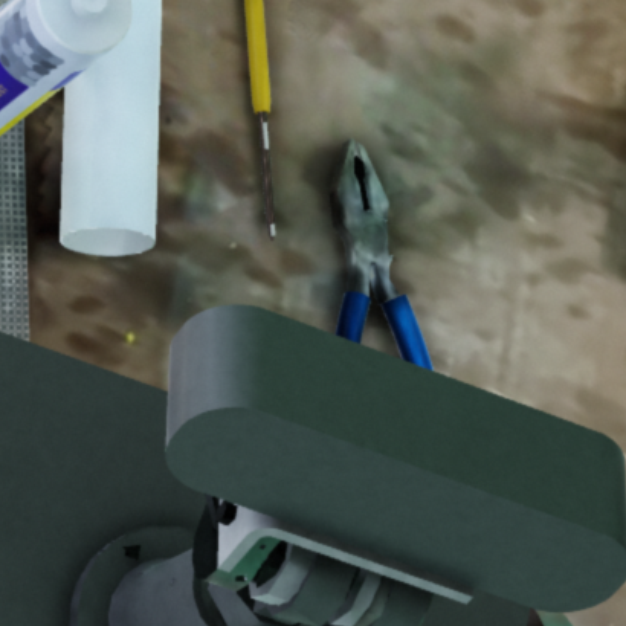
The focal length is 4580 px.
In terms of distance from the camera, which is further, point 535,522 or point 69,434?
point 69,434

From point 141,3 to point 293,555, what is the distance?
2.928ft

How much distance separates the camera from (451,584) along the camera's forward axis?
1.419 metres

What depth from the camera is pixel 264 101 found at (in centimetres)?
234.6

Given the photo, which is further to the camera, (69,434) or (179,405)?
(69,434)

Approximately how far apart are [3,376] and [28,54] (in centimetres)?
56.2

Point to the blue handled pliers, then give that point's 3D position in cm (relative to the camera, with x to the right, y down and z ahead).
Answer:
(371, 258), at (3.0, -2.8, 234.7)

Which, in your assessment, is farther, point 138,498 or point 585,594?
point 138,498

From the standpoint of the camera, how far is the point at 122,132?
2261mm

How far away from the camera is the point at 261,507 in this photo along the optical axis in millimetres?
1394

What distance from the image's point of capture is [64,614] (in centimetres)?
152.9

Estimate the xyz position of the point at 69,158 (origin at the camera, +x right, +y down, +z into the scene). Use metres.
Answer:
(-0.120, -0.077, 2.267)

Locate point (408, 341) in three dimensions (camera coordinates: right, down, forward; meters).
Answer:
(0.049, 0.014, 2.344)

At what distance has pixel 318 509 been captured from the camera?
4.575ft

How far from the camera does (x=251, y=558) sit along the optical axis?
142.1 centimetres

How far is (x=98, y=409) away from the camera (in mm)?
1554

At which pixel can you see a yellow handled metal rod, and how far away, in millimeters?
(263,67), 2350 millimeters

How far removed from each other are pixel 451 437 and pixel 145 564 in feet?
0.589

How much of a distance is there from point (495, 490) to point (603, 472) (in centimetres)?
4.6
